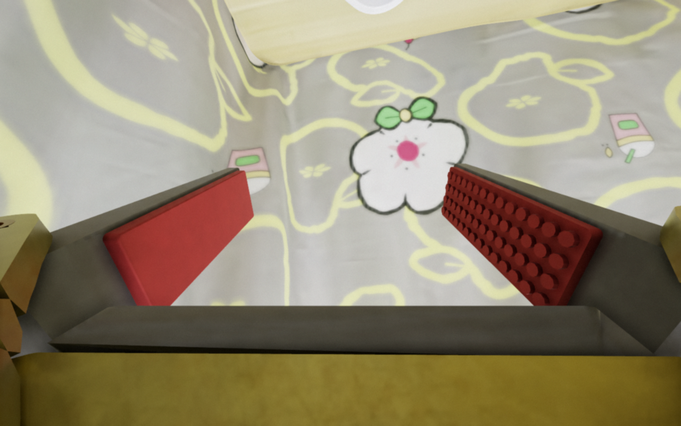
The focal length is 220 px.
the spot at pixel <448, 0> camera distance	34.9 centimeters
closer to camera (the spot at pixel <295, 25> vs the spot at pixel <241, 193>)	the spot at pixel <241, 193>
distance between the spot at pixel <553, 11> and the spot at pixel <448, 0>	20.2 centimeters
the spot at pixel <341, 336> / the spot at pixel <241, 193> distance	8.1 centimeters
